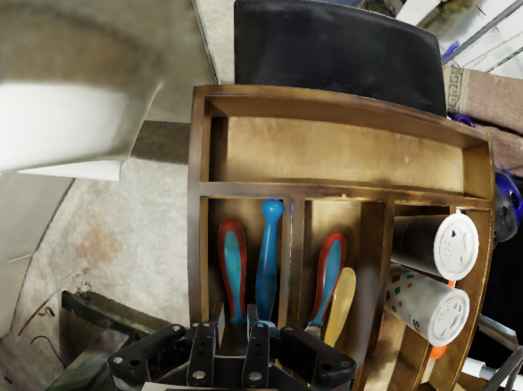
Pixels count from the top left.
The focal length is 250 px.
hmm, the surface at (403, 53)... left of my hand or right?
right
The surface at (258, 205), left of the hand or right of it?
right
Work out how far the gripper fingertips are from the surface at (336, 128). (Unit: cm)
18.1
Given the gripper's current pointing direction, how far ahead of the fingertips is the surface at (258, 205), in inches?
0.5
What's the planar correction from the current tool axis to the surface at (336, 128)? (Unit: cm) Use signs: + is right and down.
8.7, -15.8
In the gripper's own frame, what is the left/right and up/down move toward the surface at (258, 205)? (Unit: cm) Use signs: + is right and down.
1.8, -9.0
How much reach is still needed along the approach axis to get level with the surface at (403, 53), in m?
0.007
